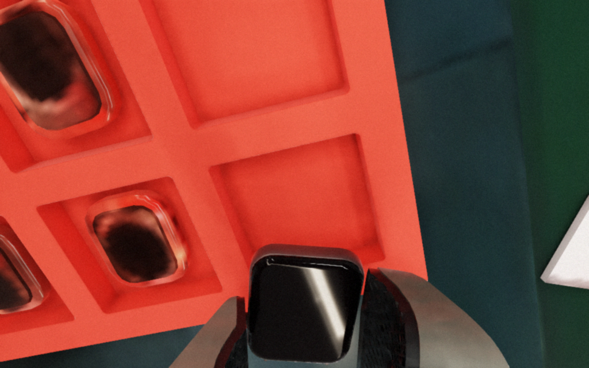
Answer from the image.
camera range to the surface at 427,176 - 141 mm.
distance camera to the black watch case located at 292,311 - 106 mm.
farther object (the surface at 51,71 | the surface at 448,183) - The surface at 448,183.
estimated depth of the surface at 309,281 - 102 mm.
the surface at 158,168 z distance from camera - 114 mm.
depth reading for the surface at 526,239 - 153 mm.
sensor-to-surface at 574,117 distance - 138 mm.
